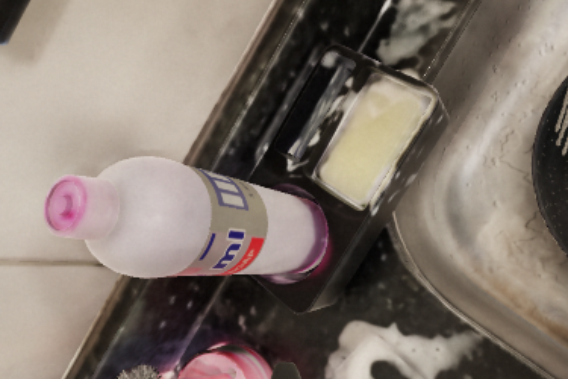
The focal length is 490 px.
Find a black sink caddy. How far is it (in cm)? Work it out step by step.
Position in the image: (327, 281)
Edges: (271, 144), (390, 215)
Span in pixels = √((390 − 271)² + (215 − 144)²) = 139 px
Real span ≈ 11.7 cm
Depth = focal length × real span ÷ span in pixels = 490 × 11.7 ÷ 139 = 41.2 cm
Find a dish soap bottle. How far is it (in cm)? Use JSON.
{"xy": [156, 196], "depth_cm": 23.7}
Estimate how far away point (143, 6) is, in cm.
30.1
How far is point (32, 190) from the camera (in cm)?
30.8
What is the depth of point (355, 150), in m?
0.40
